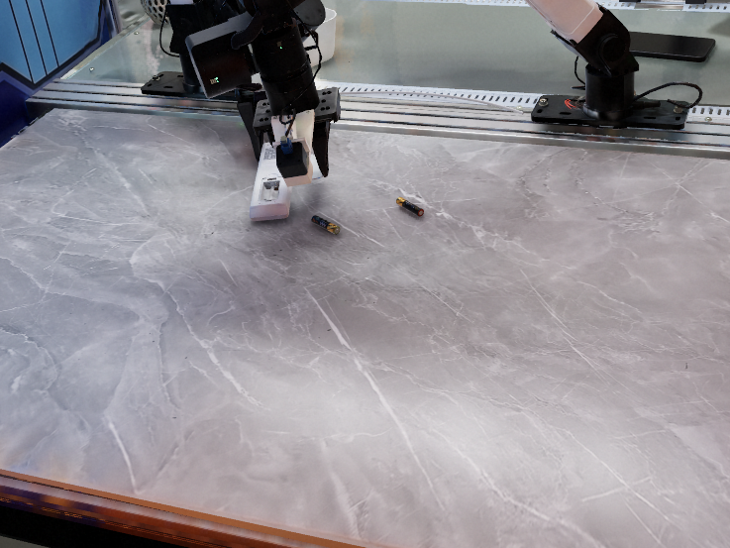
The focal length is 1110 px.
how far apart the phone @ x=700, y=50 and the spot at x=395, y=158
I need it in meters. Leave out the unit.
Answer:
0.52
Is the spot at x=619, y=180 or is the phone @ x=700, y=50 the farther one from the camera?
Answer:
phone @ x=700, y=50
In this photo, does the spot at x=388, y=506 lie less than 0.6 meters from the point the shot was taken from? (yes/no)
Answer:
no
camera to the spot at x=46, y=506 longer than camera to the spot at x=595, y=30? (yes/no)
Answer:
no
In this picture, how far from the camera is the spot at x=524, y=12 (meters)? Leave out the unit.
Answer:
1.87
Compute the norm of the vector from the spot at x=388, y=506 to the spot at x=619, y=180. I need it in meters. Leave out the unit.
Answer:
0.60
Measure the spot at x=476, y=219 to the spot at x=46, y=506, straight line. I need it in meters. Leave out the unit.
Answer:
0.58
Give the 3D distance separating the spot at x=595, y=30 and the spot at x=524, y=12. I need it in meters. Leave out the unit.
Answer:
0.52
